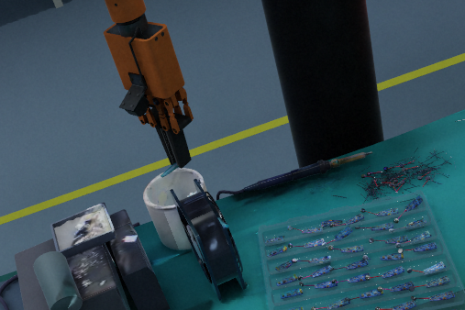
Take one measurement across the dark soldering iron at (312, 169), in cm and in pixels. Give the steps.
Real size ≈ 17.6 cm
Endpoints: (251, 190), (366, 152)
Size in pixels = √((366 − 251)² + (190 − 152)²) = 121 px
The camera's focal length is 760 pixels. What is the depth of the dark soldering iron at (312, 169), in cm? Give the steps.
Depth = focal length × real size / size in pixels = 760 × 17.6 / 121 = 110.5 cm
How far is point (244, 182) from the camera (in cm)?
240.5
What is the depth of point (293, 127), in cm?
130.1
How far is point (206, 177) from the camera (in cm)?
247.8
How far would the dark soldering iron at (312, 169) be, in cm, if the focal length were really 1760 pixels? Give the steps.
Depth = focal length × real size / size in pixels = 1760 × 17.6 / 121 = 256.0 cm
